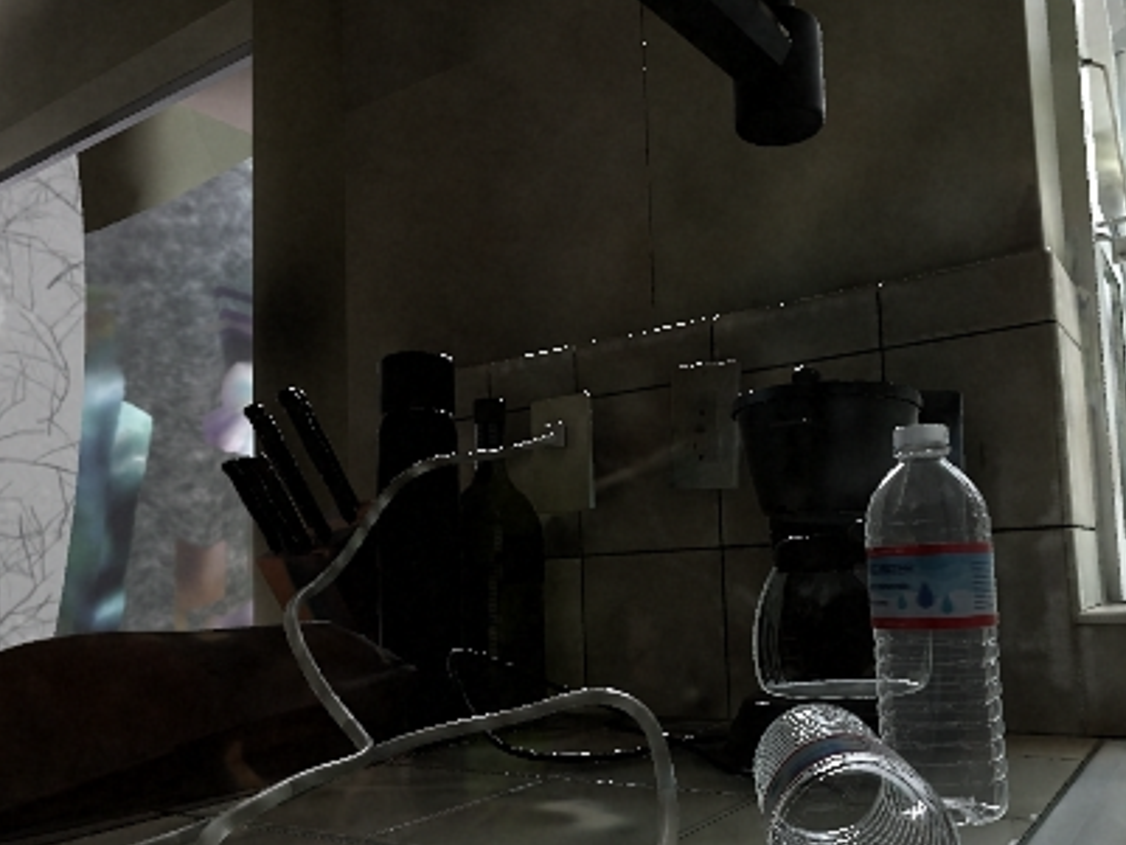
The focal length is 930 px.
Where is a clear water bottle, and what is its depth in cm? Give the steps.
Pixel: (919, 720)
Endpoints: (873, 638), (996, 630)
Apparent size = √((996 − 873)² + (638 − 630)²) = 123 px
Actual size ≈ 6.0 cm
Depth = focal length × actual size / apparent size = 930 × 6.0 / 123 = 45.4 cm
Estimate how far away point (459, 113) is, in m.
1.02
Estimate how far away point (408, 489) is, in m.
0.80
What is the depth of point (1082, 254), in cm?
79.6
